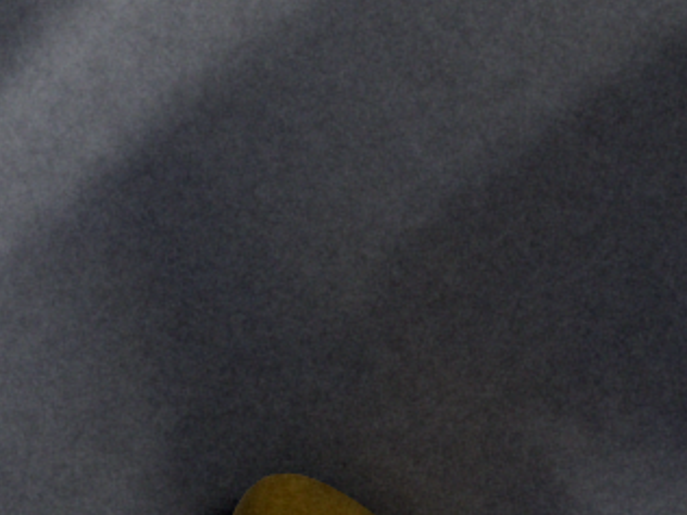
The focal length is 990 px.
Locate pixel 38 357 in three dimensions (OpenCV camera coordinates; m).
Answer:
(-0.042, 0.014, 0.133)

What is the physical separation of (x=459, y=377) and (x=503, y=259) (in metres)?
0.016

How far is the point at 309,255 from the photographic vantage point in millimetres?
131

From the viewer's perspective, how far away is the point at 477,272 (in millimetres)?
130

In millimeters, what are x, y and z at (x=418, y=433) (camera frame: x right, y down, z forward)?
(10, 23, 133)

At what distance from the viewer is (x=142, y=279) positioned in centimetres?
13.2

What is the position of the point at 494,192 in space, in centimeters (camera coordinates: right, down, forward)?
(1.9, -0.8, 12.9)

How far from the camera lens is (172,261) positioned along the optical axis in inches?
5.17

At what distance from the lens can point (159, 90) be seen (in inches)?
5.09

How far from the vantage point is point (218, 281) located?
0.431 feet

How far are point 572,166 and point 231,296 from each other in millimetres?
46

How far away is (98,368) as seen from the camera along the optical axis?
0.437ft

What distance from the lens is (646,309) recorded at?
130 mm

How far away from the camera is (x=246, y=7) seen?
0.419ft
